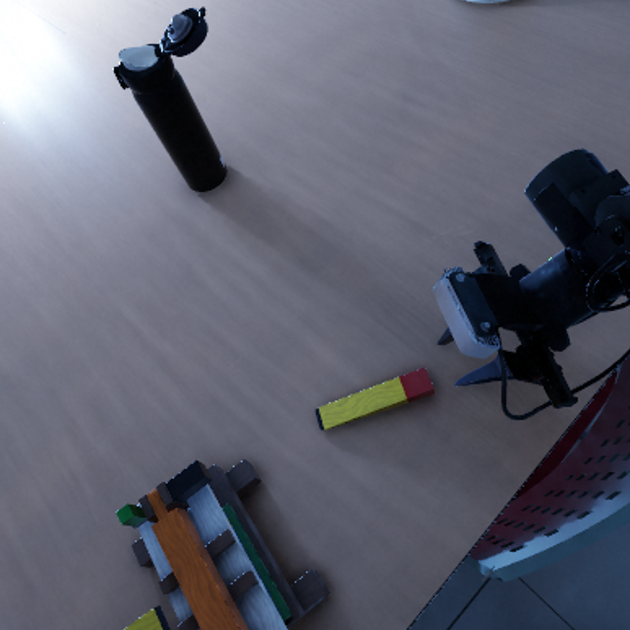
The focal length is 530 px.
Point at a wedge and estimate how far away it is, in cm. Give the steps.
Position in the image: (331, 415)
Endpoints: (317, 418), (429, 380)
Size in the image = √((429 - 317)² + (418 - 380)²) = 118 px
Real size ≈ 12.8 cm
Depth = focal length · real size / size in the image = 530 · 12.8 / 118 = 57.5 cm
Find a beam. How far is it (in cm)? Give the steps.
Position in the image: (191, 555)
Endpoints: (192, 608), (227, 591)
Size in the image = √((227 - 192)² + (608 - 591)²) = 39 px
Real size ≈ 3.0 cm
Depth = focal length · real size / size in the image = 530 · 3.0 / 39 = 40.8 cm
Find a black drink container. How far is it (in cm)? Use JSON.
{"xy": [189, 137], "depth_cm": 70.3}
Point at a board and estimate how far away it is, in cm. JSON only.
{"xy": [253, 612], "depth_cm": 43.5}
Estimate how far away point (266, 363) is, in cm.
62.9
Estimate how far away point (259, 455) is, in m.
0.577
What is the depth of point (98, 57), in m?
1.026
